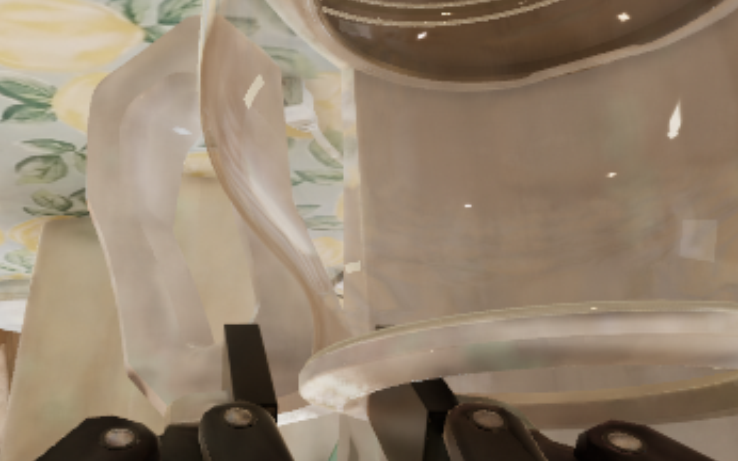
* **the spot at pixel <340, 372> observed depth:** 148 millimeters
* **foreground pick, the spot at pixel <67, 366> vs the spot at pixel <303, 323>:** the spot at pixel <303, 323>
* **the spot at pixel <24, 348> observed depth:** 529 millimeters
* **the spot at pixel <182, 90> camera distance:** 241 millimeters
* **spatial distance the spot at pixel <75, 28> to the spot at pixel <24, 348>:** 273 millimeters
* **camera depth of the spot at pixel <75, 28>:** 354 millimeters
* **the spot at pixel <18, 246> camera depth:** 623 millimeters
* **3D dist the spot at pixel <67, 366> to the spot at pixel <182, 90>:** 344 millimeters
